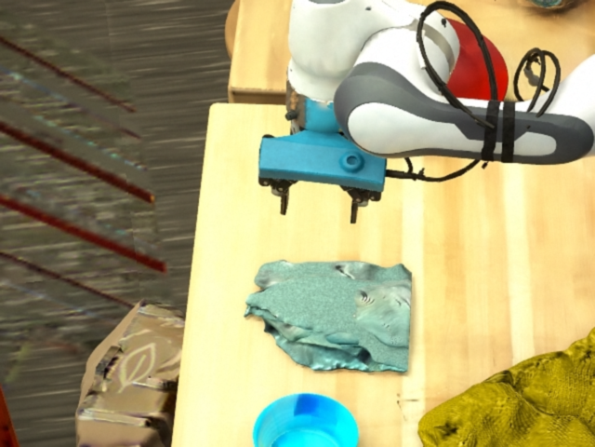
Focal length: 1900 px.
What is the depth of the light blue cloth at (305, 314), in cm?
231.7
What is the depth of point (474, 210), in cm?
244.3
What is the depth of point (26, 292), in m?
3.62
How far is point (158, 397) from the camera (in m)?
3.23
